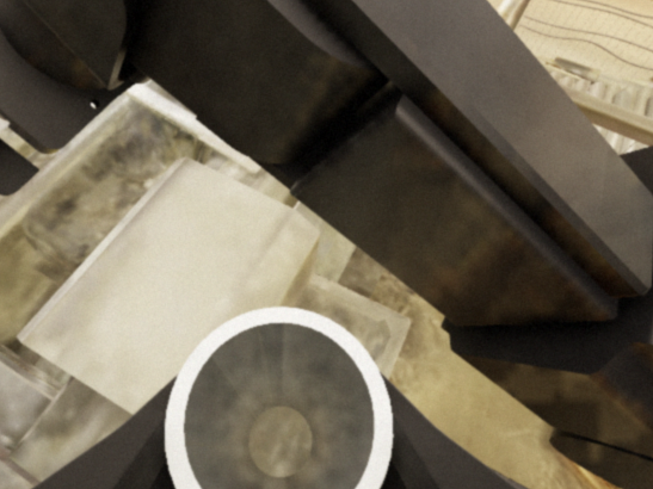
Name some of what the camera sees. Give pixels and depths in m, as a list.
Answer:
- tube (310, 369): 0.114 m

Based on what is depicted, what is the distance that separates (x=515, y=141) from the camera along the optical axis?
4.00 inches

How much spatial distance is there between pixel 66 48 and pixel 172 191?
0.094 meters

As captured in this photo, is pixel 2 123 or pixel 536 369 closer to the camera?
pixel 536 369

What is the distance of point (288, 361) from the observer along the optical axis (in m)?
0.115

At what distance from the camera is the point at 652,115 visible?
1180 mm

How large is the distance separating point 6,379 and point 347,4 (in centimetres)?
28.1

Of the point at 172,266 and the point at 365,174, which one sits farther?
the point at 172,266

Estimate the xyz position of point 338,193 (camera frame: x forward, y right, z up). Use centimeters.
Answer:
(13.0, 0.2, 1.7)

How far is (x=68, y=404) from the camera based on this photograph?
185 millimetres

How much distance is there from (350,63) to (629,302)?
0.119m

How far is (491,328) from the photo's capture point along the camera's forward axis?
167 mm

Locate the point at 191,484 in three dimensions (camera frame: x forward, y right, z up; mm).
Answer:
(64, -25, -44)

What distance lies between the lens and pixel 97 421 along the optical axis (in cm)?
18.3

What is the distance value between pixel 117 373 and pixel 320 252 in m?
0.290

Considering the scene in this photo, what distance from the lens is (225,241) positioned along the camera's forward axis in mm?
203

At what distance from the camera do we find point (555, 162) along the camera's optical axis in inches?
4.33

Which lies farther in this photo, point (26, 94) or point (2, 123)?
point (2, 123)
